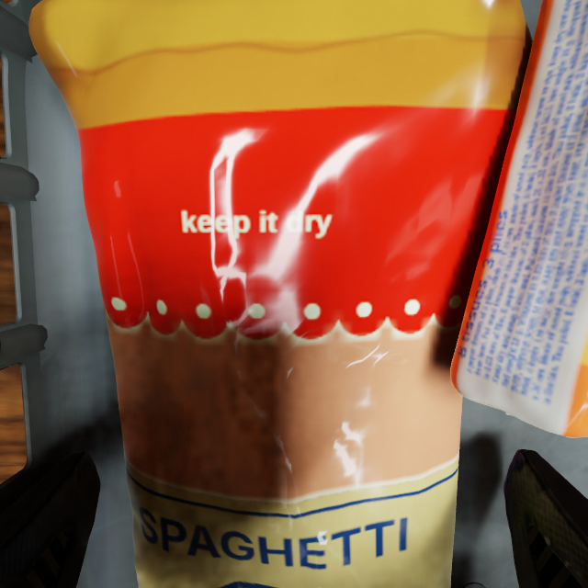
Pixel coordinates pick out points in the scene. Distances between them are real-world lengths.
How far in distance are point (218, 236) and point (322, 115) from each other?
0.027 meters

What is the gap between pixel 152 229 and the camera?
0.074m

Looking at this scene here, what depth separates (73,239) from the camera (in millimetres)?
109

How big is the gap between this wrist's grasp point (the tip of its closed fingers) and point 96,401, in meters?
0.059

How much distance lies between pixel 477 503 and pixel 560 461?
0.080 feet

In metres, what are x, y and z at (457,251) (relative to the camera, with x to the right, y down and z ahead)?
(0.031, -0.008, 0.080)

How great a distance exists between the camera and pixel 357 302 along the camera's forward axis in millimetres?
77

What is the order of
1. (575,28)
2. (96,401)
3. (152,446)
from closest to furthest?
1. (575,28)
2. (152,446)
3. (96,401)

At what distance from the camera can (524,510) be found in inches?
3.71

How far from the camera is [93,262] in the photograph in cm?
11.2

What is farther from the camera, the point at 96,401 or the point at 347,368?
the point at 96,401

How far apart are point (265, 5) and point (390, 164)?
1.30 inches

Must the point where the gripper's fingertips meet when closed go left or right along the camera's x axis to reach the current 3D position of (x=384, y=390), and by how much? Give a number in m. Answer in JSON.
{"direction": "right", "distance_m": 0.018}

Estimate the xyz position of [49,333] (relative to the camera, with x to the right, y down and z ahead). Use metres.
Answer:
(-0.062, 0.010, 0.106)

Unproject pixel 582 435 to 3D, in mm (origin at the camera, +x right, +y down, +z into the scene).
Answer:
(43, 21, 62)

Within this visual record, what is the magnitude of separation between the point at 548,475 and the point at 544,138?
0.070m

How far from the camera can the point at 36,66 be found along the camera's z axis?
96 mm

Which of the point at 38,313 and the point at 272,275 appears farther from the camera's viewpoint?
the point at 38,313

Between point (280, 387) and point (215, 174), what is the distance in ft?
0.131

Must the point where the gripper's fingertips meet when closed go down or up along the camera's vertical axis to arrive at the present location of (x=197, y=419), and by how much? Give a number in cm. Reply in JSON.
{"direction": "up", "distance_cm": 1.9}

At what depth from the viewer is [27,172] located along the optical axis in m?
0.096

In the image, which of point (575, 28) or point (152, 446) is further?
point (152, 446)

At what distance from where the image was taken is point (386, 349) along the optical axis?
3.21 inches

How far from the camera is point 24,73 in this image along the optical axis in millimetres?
94

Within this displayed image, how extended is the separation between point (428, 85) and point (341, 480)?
0.252 feet

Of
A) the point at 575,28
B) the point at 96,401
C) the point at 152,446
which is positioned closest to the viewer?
the point at 575,28

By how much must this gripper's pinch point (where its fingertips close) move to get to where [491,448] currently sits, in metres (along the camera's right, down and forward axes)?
(0.052, -0.003, 0.008)
